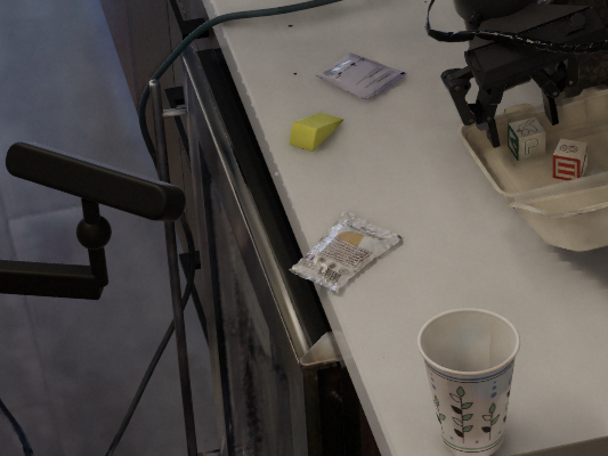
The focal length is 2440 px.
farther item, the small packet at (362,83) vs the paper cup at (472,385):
the small packet
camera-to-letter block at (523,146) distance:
253 centimeters
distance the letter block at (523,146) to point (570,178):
6 centimeters
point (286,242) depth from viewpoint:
255 centimeters
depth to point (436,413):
218 centimeters
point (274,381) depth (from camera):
262 centimeters
